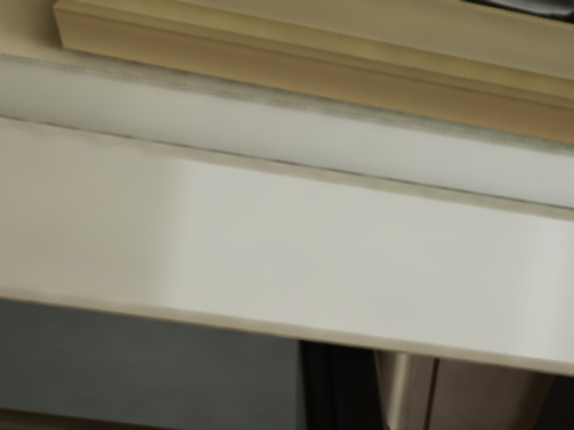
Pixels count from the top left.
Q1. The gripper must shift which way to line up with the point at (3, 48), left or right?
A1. Left

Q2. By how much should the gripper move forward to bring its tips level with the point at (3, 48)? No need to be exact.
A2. 12 cm

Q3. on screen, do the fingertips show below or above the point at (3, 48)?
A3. Below

